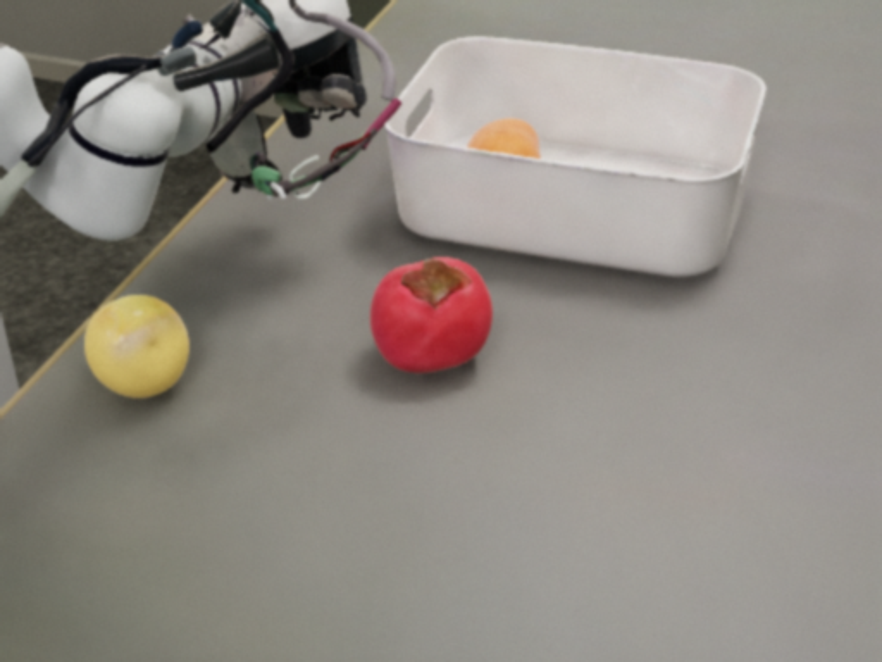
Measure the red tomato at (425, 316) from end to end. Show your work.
Real size: about 8.4 cm
Edges: (370, 330), (490, 300)
Size in the image = sqrt((490 - 370)^2 + (330 - 300)^2) = 124 px
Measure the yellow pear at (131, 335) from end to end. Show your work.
Real size: about 6.9 cm
Edges: (113, 300), (160, 392)
Size in the image = sqrt((160 - 113)^2 + (392 - 300)^2) = 103 px
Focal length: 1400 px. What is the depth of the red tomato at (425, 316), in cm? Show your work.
Distance from the camera = focal length * real size / size in the image = 1400 * 8.4 / 124 = 94.8 cm
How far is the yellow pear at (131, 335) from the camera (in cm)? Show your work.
Distance from the camera = focal length * real size / size in the image = 1400 * 6.9 / 103 = 93.8 cm
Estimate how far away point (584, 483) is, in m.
0.874
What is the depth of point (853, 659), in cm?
75.5
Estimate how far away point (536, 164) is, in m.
1.027
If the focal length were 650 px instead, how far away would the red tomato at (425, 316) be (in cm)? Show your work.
Distance from the camera = focal length * real size / size in the image = 650 * 8.4 / 124 = 44.0 cm
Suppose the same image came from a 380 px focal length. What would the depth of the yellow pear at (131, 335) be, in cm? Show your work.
Distance from the camera = focal length * real size / size in the image = 380 * 6.9 / 103 = 25.5 cm
